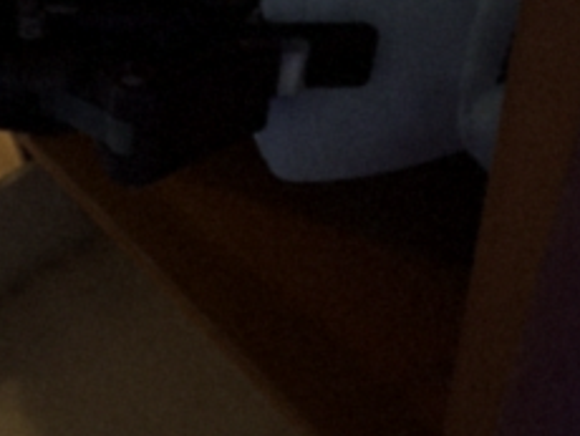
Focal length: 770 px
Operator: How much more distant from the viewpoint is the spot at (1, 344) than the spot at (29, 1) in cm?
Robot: 27.9
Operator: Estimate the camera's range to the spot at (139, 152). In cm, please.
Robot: 18.6
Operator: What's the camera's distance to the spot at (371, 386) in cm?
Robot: 34.8
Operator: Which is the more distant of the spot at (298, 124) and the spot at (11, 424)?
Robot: spot at (11, 424)
